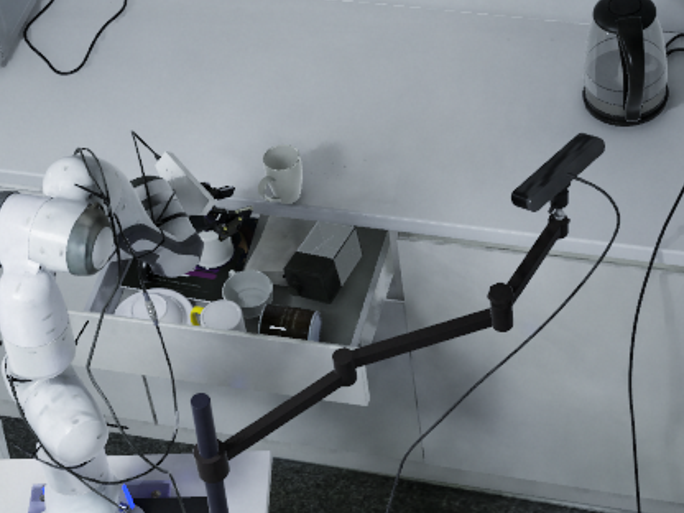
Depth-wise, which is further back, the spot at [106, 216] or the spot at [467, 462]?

The spot at [467, 462].

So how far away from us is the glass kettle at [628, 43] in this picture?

Roughly 4.14 meters.

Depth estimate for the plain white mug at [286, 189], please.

Roughly 4.23 meters.

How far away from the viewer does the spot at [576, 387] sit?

Roughly 4.46 meters.

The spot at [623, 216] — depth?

Roughly 4.17 meters.

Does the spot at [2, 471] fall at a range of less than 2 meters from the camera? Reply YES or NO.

NO.

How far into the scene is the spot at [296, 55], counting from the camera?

Roughly 4.55 meters.

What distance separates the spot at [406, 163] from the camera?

Roughly 4.32 meters.

